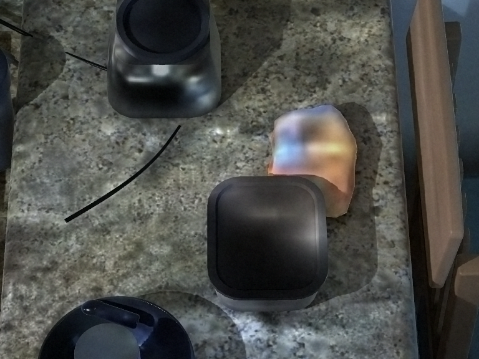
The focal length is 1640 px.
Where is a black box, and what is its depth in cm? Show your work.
Position in the image: (277, 240)
Edge pixels: (267, 175), (267, 311)
Span in the image = 311 − 175 = 136 px
True span ≈ 17.1 cm
Distance = focal length × true span / span in the image = 1640 × 17.1 / 136 = 206.2 cm
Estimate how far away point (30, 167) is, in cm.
211.7
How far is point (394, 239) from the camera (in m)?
2.050
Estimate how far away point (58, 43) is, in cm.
222.4
